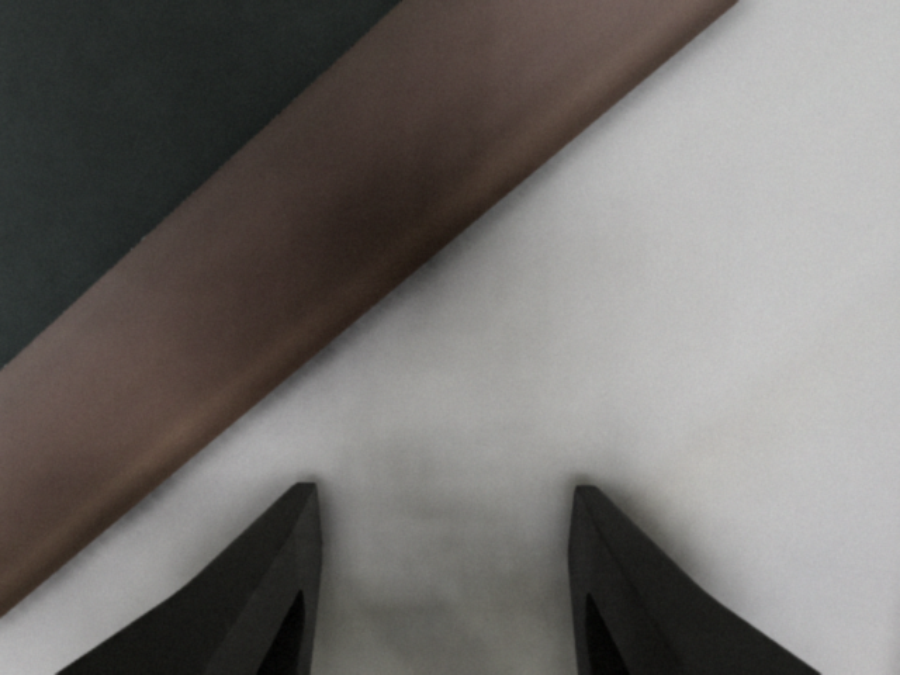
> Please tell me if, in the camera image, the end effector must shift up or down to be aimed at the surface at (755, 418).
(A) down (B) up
B
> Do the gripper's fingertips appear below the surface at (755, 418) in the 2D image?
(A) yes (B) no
A
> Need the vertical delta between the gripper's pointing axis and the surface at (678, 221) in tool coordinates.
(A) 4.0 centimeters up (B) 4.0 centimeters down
A
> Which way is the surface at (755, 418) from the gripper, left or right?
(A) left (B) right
B
